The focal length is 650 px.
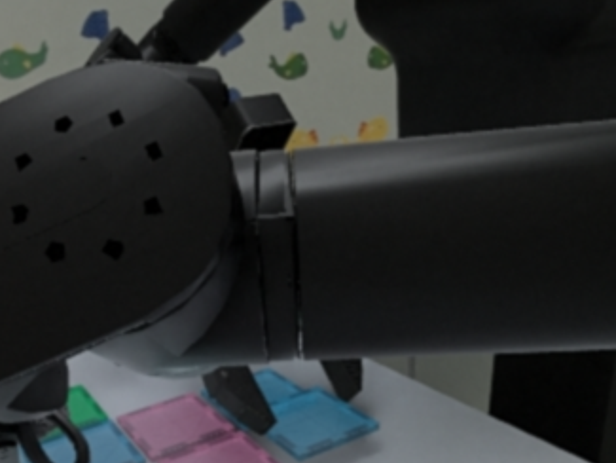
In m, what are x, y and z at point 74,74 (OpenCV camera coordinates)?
(-0.066, -0.043, 0.179)

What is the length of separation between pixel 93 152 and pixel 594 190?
0.459 feet

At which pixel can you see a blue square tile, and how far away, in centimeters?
(332,424), 48.3 centimeters

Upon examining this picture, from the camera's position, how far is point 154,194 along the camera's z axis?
0.534 feet

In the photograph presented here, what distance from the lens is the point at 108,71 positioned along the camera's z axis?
0.585 feet

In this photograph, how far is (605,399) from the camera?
0.79 meters

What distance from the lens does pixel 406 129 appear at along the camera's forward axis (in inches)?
27.51

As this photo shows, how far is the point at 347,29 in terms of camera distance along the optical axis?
1.23 meters

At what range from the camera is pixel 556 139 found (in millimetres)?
216

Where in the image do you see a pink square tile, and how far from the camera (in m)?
[169, 427], 0.503 m

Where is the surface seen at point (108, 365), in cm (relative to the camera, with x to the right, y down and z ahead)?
(-20.7, 13.8, 62.9)

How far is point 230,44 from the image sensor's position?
1092mm

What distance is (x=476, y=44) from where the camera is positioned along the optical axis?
1.976 ft
